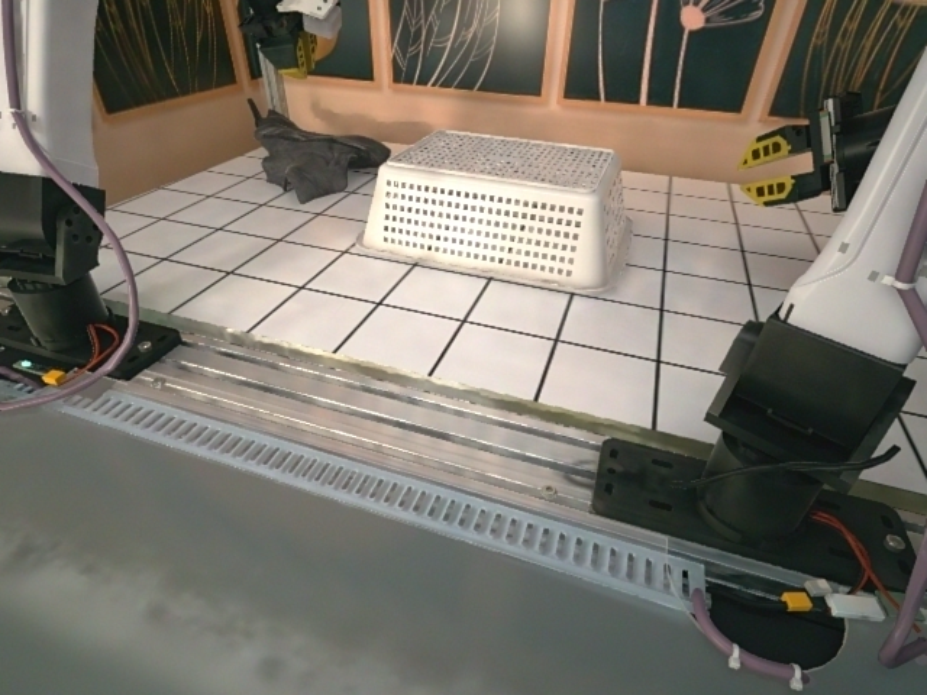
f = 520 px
Check the length of the white plastic basket seen at (594, 241). Measure in inches.
About 14.3in

What's the depth of the white plastic basket seen at (594, 241) in this frame (inches)?
About 23.3in

